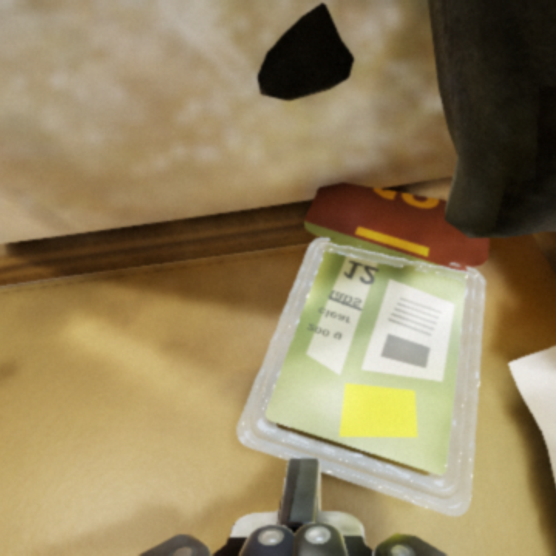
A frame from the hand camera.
Q: Where do I need to move, side to side and up and down, to be pointing at the green blister pack @ (400, 391)?
A: 3.8cm right and 3.0cm down
B: 3.8cm left and 3.0cm up
C: 3.8cm right and 3.0cm up
D: 3.8cm left and 3.0cm down
A: C
Q: As viewed from the wrist camera, by how much is pixel (36, 374) above or below the gripper's line?
A: 3.0cm up
B: 3.0cm down
A: A
Q: hand lined up w/ pixel (278, 308) to within 4cm?
A: Yes
B: No
A: B
Q: Looking at this frame, how far are the fingertips from pixel (532, 320)?
A: 65.1cm
B: 31.6cm
C: 15.4cm
A: C
Q: what sideways move puts the gripper in line with pixel (36, 374)?
A: 12.7cm left
B: 12.7cm right
A: A
Q: What is the forward (approach-axis) distance from the jaw tips to the green blister pack @ (400, 391)?
A: 1.4cm
Q: What is the remaining forward travel for the fingers to reach pixel (36, 374)?
A: 4.0cm
B: 8.0cm
C: 16.1cm
D: 2.0cm
A: A
